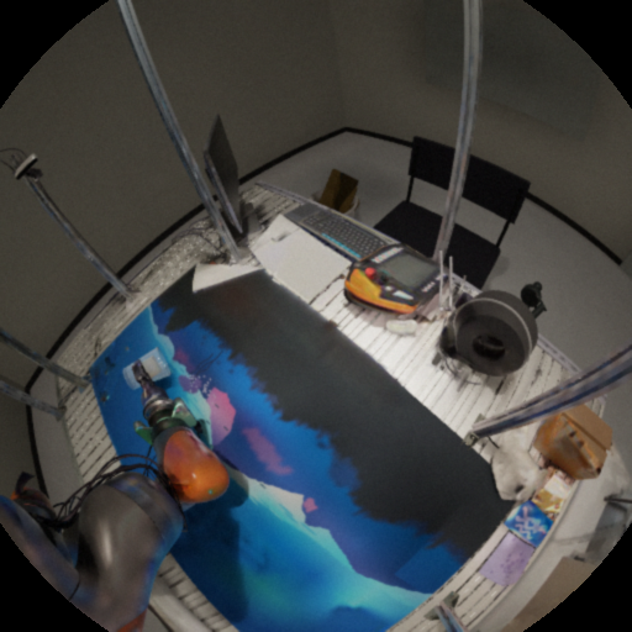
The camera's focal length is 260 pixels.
What depth would a depth sensor at the camera report for the white paper sheets seen at (310, 266)? Measure in centimeters. Number only.
Answer:
85.7
Estimate how far from the lens the brown cardboard box seen at (574, 431) is. Measure in centimeters. Number only.
Answer:
36.5
What is the depth value of the clear cup seen at (154, 368)? Measure in centimeters. Number only.
Answer:
61.0
Which one is less deep in the scene, the black computer monitor seen at (231, 207) or the lavender packet seen at (511, 536)?
Answer:
lavender packet
Is the spot at pixel (298, 203) more remote from the camera than the spot at pixel (546, 451)? Write 1 for yes and 0 for no.
Answer:
1
the spot at pixel (378, 541) vs the spot at pixel (96, 462), which is further away
Answer:
spot at pixel (96, 462)
Which lies at the greater depth: the spot at pixel (316, 482) or the spot at pixel (191, 478)?
Answer:
spot at pixel (316, 482)
I'd like the distance from the camera to the spot at pixel (158, 499). Measure in centimeters. Number only.
Answer:
24.6
